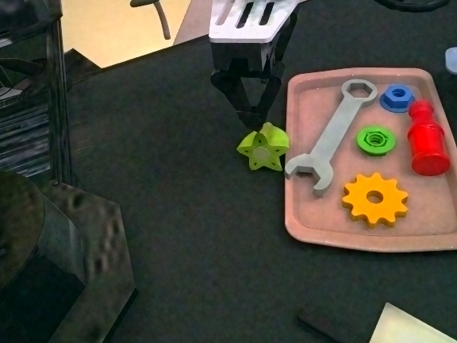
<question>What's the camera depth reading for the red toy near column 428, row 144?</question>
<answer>About 0.376 m</answer>
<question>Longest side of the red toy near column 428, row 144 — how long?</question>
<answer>About 0.076 m</answer>
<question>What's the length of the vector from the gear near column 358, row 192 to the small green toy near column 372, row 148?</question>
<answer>About 0.050 m</answer>
